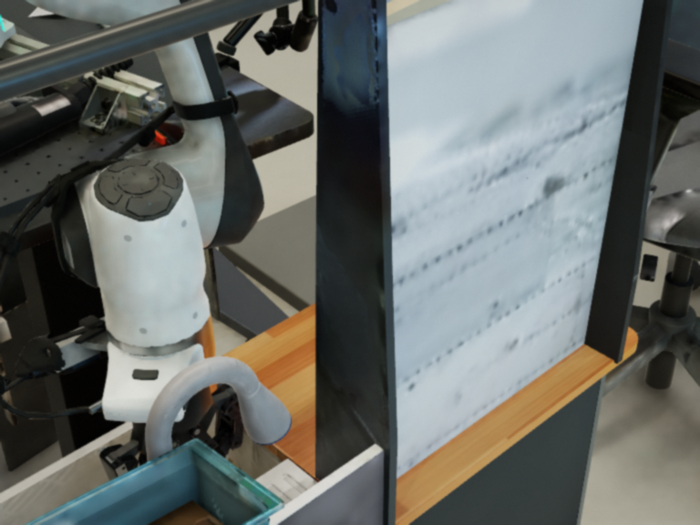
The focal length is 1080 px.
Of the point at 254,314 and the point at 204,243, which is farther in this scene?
the point at 254,314

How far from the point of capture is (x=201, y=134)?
92.7cm

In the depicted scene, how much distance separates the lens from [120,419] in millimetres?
856

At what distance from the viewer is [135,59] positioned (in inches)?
55.48

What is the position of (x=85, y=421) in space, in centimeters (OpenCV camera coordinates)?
(-33.1, 19.9, 134.8)

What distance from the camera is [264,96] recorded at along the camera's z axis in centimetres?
131.8

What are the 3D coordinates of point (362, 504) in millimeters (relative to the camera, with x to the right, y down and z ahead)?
(10, 202, 898)

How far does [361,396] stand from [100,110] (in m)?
0.551

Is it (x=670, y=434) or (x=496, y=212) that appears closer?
(x=496, y=212)

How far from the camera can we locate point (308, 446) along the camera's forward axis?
40.57 inches

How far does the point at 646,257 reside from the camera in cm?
165.7

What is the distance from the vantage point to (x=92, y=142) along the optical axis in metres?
1.198

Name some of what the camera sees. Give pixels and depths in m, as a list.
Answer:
- grey faucet spout (261, 424): 0.846 m

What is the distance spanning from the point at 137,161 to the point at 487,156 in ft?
0.916

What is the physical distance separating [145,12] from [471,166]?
28.8 centimetres

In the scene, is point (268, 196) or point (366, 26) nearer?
point (366, 26)

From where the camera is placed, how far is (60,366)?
93.4 centimetres

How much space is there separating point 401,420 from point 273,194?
161.8 centimetres
